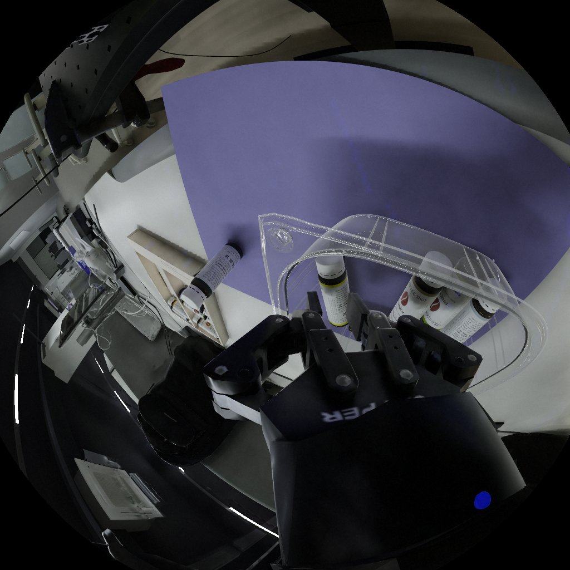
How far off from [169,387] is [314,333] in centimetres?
76.2

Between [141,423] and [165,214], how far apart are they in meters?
0.714

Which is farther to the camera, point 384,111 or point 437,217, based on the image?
point 437,217

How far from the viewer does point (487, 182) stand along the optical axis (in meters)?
0.076

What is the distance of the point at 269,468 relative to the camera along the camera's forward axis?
0.525m

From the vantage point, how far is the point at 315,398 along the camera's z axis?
72 mm

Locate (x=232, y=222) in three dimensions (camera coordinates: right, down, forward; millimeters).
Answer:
(-51, -60, 207)

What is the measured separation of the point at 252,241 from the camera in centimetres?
21.4

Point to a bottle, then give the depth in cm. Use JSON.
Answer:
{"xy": [337, 288], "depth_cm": 16.9}

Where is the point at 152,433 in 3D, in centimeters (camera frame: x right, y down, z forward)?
(-42.7, 47.7, 51.3)

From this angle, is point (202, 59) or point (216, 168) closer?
point (216, 168)

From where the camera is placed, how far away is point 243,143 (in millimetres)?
136

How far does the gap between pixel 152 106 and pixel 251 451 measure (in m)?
0.865

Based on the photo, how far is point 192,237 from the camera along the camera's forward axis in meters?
0.267

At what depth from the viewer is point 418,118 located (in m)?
0.076

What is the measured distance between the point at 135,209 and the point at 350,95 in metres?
0.348

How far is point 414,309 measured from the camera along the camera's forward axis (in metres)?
0.141

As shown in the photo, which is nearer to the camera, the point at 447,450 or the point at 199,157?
the point at 447,450
